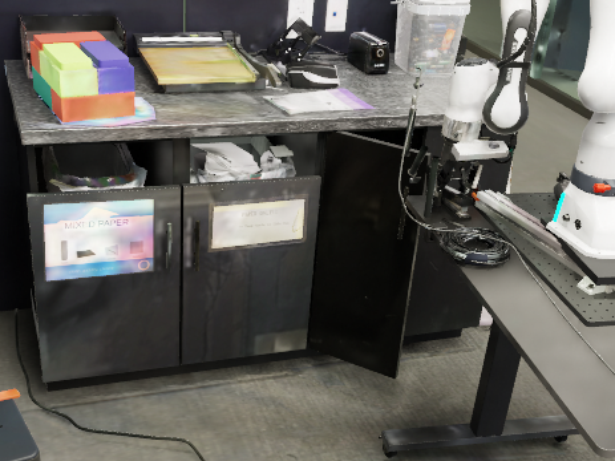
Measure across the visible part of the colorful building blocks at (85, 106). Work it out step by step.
Actual size ≈ 20.9 cm
Edges: (52, 104), (135, 109)
Size in the image = √((135 - 52)² + (109 - 104)²) = 83 px
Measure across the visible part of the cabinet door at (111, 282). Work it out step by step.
Actual size ≈ 39.6 cm
Edges: (34, 288), (179, 278)
Size in the image = √((179 - 34)² + (288 - 278)²) = 145 px
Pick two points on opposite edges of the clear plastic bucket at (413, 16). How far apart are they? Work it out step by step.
Actual size ≈ 21.6 cm
Edges: (396, 38), (460, 38)
Size in the image = 460 - 396 = 64 px
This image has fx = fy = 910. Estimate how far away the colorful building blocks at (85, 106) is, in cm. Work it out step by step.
Distance = focal length · actual size / size in the image = 910 · 20.9 / 83 = 229.1 cm
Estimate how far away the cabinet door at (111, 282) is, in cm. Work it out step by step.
Distance = focal length · actual size / size in the image = 910 · 39.6 / 145 = 248.5 cm
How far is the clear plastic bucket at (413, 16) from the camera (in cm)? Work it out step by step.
Distance = focal length · actual size / size in the image = 910 · 21.6 / 64 = 307.1 cm
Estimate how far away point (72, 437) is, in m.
2.598
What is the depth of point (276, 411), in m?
2.779
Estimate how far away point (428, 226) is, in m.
2.063
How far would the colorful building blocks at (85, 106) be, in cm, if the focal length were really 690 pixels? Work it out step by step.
Distance = focal length · actual size / size in the image = 690 · 20.9 / 83 = 173.7 cm
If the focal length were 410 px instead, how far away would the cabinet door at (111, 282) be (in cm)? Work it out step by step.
Distance = focal length · actual size / size in the image = 410 · 39.6 / 145 = 112.0 cm
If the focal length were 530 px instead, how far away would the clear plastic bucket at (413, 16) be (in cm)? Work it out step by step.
Distance = focal length · actual size / size in the image = 530 · 21.6 / 64 = 178.9 cm
